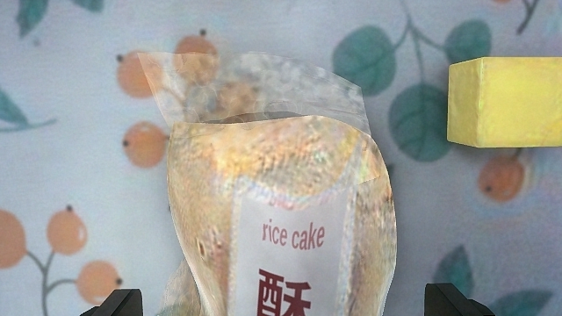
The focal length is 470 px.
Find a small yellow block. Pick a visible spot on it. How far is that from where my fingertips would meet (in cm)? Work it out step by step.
Where the fingertips would meet: pixel (283, 307), depth ≈ 14.7 cm
Small yellow block: pixel (533, 104), depth ≈ 17.4 cm
Forward = object depth - fingertip depth = 17.4 - 14.7 = 2.7 cm
Right of the fingertips ≈ 9.3 cm
Down from the fingertips ≈ -6.7 cm
Distance = √(forward² + right² + down²) = √(2.7² + 9.3² + (-6.7)²) = 11.8 cm
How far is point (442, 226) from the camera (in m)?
0.216
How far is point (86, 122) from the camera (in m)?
0.209
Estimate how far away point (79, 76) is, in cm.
20.8
